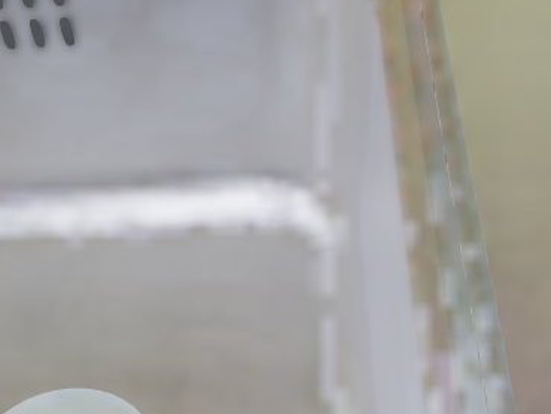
what's the real distance pixel (538, 320) to pixel (390, 104)
Answer in centimeters.
11.7
Check if pixel (42, 222) is closer to camera than pixel (417, 42). (yes/no)
No.
What depth would a depth sensor at the camera report for pixel (390, 104)? Answer in centimeters.
39.4
